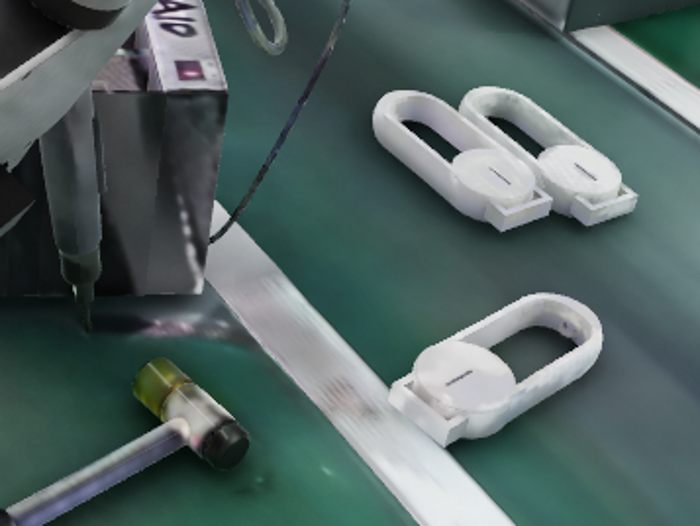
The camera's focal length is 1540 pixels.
In terms of distance from the camera, does the spot at pixel 312,34 exceed the spot at pixel 51,295? Yes
When you look at this picture and think about how far things are from the camera, which would you say is nearer, the spot at pixel 391,179 or the spot at pixel 602,430? Tell me briefly. Closer: the spot at pixel 602,430
So how far is the spot at pixel 261,260 from the spot at pixel 602,430? (Unit: centimeters) Tell me briefly. Around 24.2cm.
Is the camera more than 54cm away from the spot at pixel 261,260? Yes
Where along the depth axis is the spot at pixel 448,165, counting from the camera? (Unit: centimeters) Tell me briefly. Roughly 110.0cm from the viewpoint.
